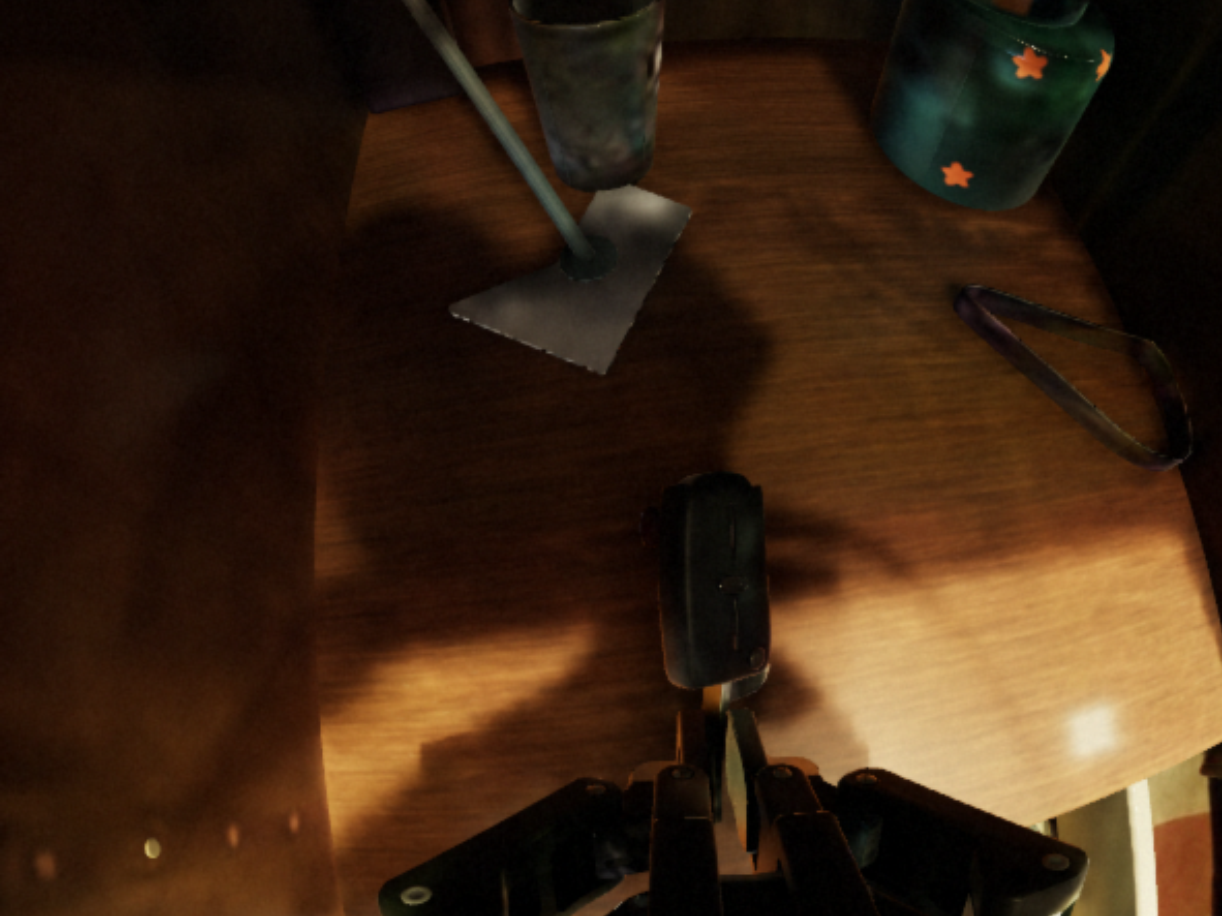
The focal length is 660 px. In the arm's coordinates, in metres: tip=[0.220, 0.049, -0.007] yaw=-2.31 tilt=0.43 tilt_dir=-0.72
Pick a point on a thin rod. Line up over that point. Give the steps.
Thin rod: at (582, 267)
Where the gripper would land: (712, 739)
Gap right in the picture ≈ -0.045 m
Gap up in the picture ≈ 0.163 m
Picture right, in the arm's axes = (cos(yaw), sin(yaw)) = (cos(-2.31), sin(-2.31)) = (-0.674, -0.739)
Picture up, in the arm's axes = (-sin(yaw), cos(yaw)) = (0.739, -0.674)
Move = gap right × picture right + gap up × picture up = -0.045 × (-0.674, -0.739) + 0.163 × (0.739, -0.674) = (0.151, -0.077) m
New position = tip + move = (0.220, 0.049) + (0.151, -0.077) = (0.371, -0.028) m
Distance to move = √(0.151² + (-0.077)²) = 0.169 m
Lined up before the move (within 0.02 m)? 0.169 ≥ 0.02, so no
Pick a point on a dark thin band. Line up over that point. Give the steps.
Dark thin band: at (1036, 369)
Where the gripper would land: (712, 739)
Gap right in the picture ≈ 0.125 m
Gap up in the picture ≈ 0.122 m
Picture right, in the arm's axes = (cos(yaw), sin(yaw)) = (cos(-2.31), sin(-2.31)) = (-0.674, -0.739)
Picture up, in the arm's axes = (-sin(yaw), cos(yaw)) = (0.739, -0.674)
Move = gap right × picture right + gap up × picture up = 0.125 × (-0.674, -0.739) + 0.122 × (0.739, -0.674) = (0.006, -0.175) m
New position = tip + move = (0.220, 0.049) + (0.006, -0.175) = (0.226, -0.126) m
Distance to move = √(0.006² + (-0.175)²) = 0.175 m
Lined up before the move (within 0.02 m)? 0.175 ≥ 0.02, so no
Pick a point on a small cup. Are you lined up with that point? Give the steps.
Small cup: at (600, 71)
Where the gripper would land: (712, 739)
Gap right in the picture ≈ -0.035 m
Gap up in the picture ≈ 0.203 m
Picture right, in the arm's axes = (cos(yaw), sin(yaw)) = (cos(-2.31), sin(-2.31)) = (-0.674, -0.739)
Picture up, in the arm's axes = (-sin(yaw), cos(yaw)) = (0.739, -0.674)
Move = gap right × picture right + gap up × picture up = -0.035 × (-0.674, -0.739) + 0.203 × (0.739, -0.674) = (0.174, -0.111) m
New position = tip + move = (0.220, 0.049) + (0.174, -0.111) = (0.394, -0.062) m
Distance to move = √(0.174² + (-0.111)²) = 0.206 m
Lined up (within 0.02 m)? 0.206 ≥ 0.02, so no
